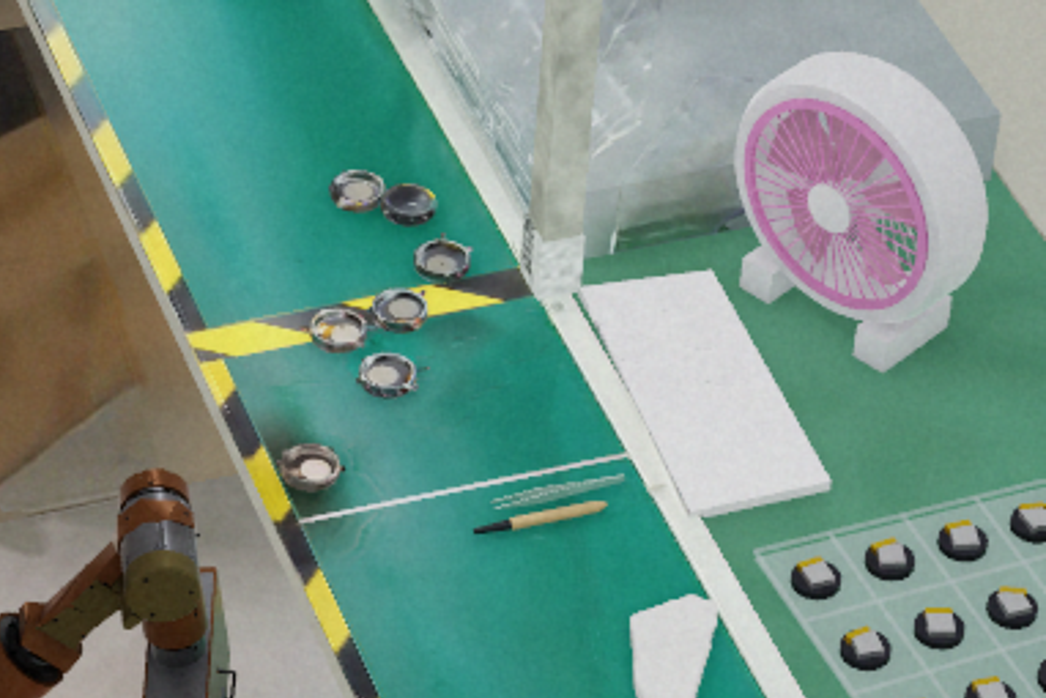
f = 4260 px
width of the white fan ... 23 centimetres
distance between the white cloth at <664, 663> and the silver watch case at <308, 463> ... 36 centimetres
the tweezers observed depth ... 341 centimetres
